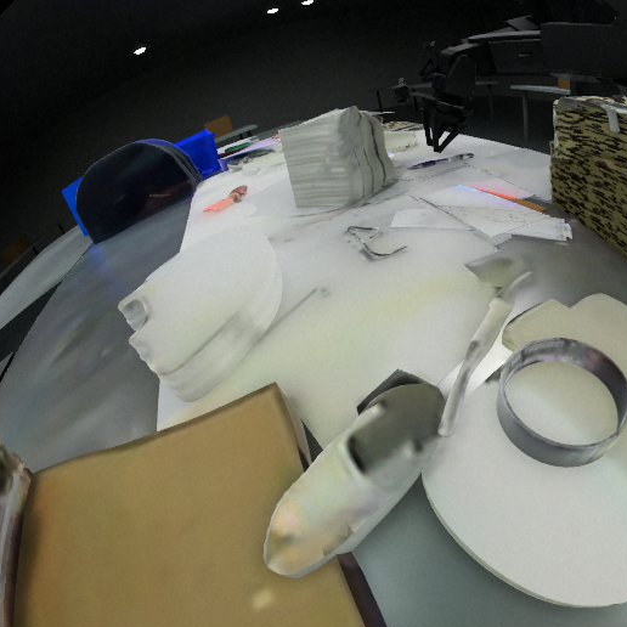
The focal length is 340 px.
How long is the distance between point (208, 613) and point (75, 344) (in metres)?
0.484

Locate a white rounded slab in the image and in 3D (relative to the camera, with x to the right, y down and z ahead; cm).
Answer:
(216, 305), at (-8.9, -0.8, 30.8)

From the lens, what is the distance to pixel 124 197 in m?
0.998

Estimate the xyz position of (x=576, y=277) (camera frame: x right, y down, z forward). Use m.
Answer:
(0.240, -0.040, 0.250)

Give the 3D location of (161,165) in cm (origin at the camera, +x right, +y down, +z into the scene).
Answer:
(-49.8, -47.4, 96.5)

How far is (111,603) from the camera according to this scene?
12.9 centimetres

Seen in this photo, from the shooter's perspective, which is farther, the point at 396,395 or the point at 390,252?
the point at 390,252

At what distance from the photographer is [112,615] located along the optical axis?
0.122 meters

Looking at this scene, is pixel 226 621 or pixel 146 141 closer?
pixel 226 621

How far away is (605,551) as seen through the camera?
0.086 m

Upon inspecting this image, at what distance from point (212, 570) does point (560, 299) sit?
12.56 inches

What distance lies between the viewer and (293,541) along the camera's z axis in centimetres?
13.2

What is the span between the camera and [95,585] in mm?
139

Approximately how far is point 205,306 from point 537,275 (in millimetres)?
311

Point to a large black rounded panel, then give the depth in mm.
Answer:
(135, 187), 988 mm

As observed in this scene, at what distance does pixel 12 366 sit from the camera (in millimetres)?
533

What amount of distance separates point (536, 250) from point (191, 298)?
1.179ft

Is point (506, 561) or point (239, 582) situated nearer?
point (506, 561)

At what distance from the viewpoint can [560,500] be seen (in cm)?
11.6
